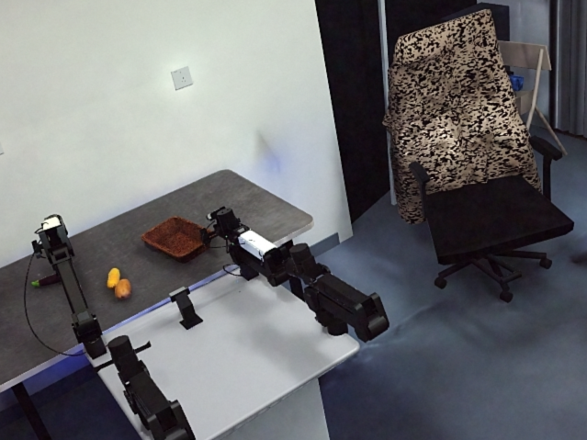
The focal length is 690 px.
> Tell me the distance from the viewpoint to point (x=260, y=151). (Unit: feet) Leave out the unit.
11.6
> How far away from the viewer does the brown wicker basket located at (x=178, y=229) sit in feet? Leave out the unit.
9.7
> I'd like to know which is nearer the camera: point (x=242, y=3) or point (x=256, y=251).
point (x=256, y=251)
